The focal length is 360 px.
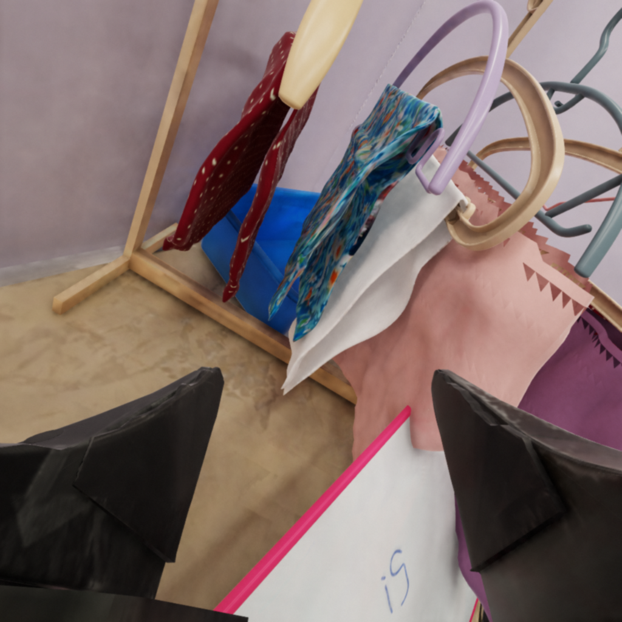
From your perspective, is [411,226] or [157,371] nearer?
[411,226]

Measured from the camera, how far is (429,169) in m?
0.342

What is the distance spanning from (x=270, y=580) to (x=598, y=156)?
1.543ft

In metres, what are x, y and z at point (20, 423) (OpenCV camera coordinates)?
(-0.284, 0.109, 0.347)

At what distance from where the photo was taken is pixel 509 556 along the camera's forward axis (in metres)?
0.088

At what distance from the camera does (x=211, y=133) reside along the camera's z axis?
56.7 cm

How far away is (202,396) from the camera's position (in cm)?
13.3

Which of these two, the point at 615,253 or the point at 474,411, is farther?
the point at 615,253

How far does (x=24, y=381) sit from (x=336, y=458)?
0.390 metres

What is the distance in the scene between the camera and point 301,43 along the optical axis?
0.612 ft

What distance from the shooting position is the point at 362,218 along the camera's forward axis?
32.0 centimetres

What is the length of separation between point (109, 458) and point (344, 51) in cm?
79.6

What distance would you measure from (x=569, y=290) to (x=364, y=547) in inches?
8.32

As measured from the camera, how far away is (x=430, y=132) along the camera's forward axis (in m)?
0.278

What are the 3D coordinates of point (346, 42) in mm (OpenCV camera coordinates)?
(66, -495, 657)

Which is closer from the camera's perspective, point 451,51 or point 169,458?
point 169,458

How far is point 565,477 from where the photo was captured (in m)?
0.067
